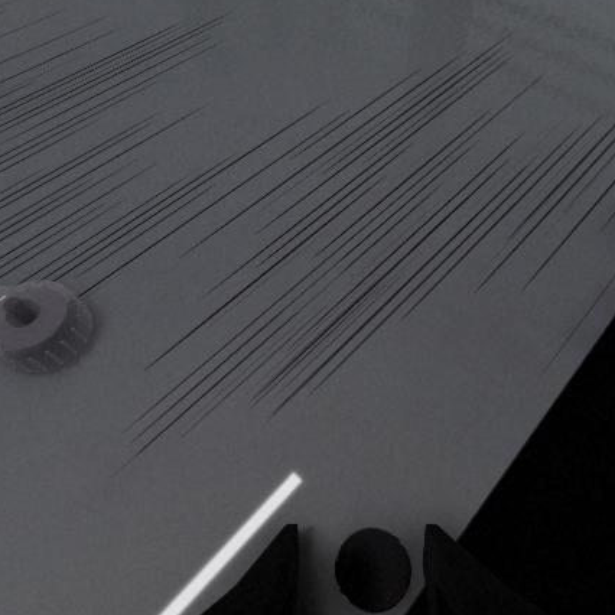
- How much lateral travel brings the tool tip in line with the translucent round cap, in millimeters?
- left: 100 mm
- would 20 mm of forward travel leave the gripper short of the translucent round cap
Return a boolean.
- true
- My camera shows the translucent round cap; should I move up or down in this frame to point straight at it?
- up
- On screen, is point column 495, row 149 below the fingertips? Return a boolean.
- false
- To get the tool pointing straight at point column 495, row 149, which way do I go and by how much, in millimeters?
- right: 66 mm; up: 112 mm
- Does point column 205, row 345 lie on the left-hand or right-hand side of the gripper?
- left
